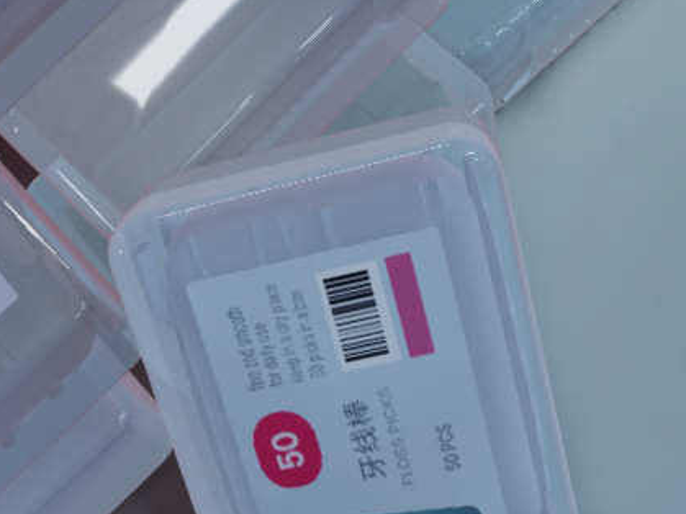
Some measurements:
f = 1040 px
viewer distance to the spot at (449, 462): 15.2 cm
the spot at (388, 262) depth estimate: 14.2 cm
the plastic box at (382, 254) observed depth: 14.2 cm
